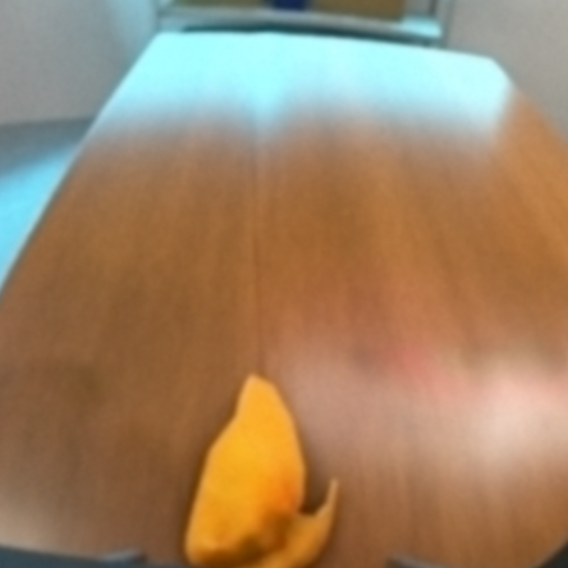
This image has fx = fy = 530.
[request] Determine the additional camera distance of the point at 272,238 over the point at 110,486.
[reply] 5.0 inches
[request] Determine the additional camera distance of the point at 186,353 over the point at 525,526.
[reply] 2.5 inches
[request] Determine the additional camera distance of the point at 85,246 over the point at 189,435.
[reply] 3.7 inches
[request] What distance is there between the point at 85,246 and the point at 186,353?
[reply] 4.4 inches
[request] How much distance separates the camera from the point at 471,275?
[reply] 12.2 inches
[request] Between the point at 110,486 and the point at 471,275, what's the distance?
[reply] 9.2 inches
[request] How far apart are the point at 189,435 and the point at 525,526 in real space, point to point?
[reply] 5.9 inches
